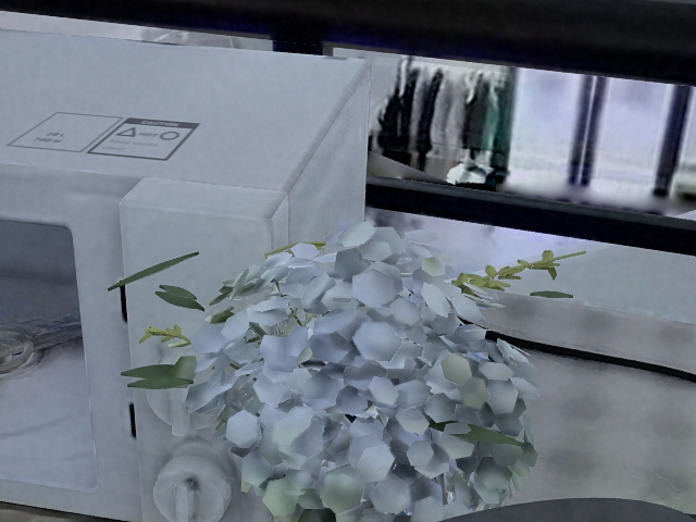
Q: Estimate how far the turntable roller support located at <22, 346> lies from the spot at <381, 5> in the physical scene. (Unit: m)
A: 0.498 m or so.
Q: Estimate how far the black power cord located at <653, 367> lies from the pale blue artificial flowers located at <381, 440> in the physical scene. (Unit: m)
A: 0.612 m or so.
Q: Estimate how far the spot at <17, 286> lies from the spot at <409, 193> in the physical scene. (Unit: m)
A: 0.442 m or so.
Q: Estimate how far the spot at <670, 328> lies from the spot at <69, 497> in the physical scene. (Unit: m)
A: 0.577 m or so.
